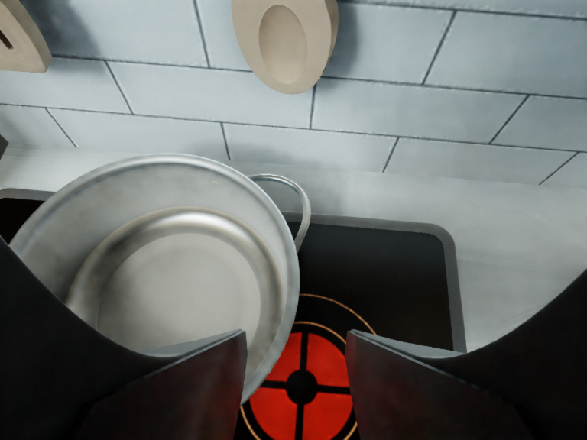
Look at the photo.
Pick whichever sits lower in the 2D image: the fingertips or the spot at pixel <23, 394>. The spot at pixel <23, 394> is lower in the 2D image.
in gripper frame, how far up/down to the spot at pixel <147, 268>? For the arm to point straight at the spot at pixel <147, 268>, its up/down shift in gripper coordinates is 0.029 meters down.
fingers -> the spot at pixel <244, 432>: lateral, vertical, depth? Move 0.024 meters to the left, 0.075 meters down and 0.014 meters forward.
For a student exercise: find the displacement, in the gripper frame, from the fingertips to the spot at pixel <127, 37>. Travel 0.073 meters to the left, 0.084 meters up and 0.093 meters forward.
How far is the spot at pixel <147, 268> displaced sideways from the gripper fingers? My estimate is 0.081 meters to the left.
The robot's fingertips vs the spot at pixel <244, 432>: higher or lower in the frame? The robot's fingertips are higher in the frame.
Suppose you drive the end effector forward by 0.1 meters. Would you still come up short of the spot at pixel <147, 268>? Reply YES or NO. NO
